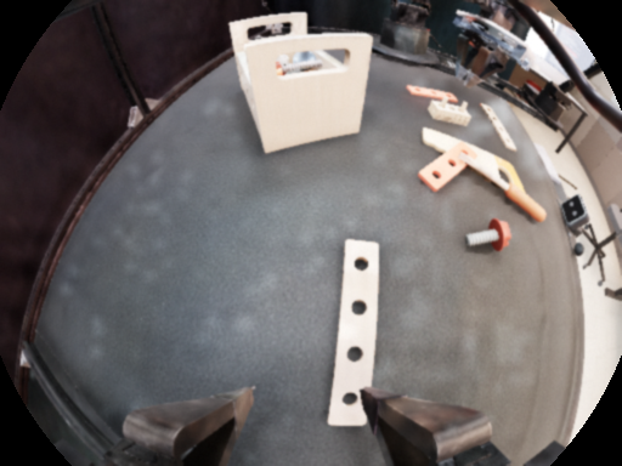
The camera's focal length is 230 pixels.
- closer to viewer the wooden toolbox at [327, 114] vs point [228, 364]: point [228, 364]
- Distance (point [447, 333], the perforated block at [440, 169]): 7.1 inches
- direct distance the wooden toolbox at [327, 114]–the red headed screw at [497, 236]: 8.8 inches
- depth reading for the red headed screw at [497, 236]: 7.0 inches
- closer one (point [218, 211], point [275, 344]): point [275, 344]
